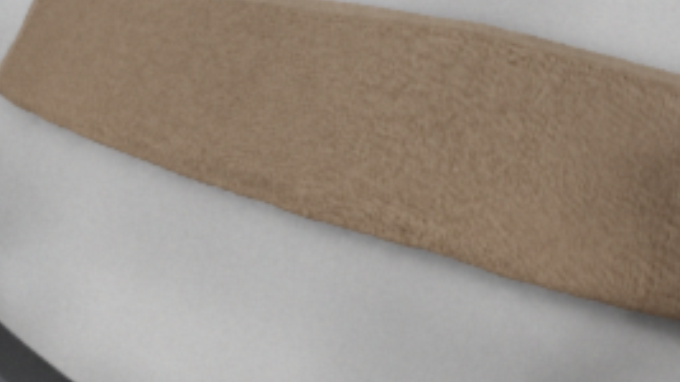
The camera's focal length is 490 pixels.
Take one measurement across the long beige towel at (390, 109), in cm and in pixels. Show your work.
True size ≈ 16.2 cm
Endpoints: (358, 231), (416, 12)
Size in pixels = √((416 − 358)² + (231 − 12)²) = 227 px
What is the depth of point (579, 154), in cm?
29.4
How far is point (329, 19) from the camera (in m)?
0.355
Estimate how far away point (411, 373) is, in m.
0.308
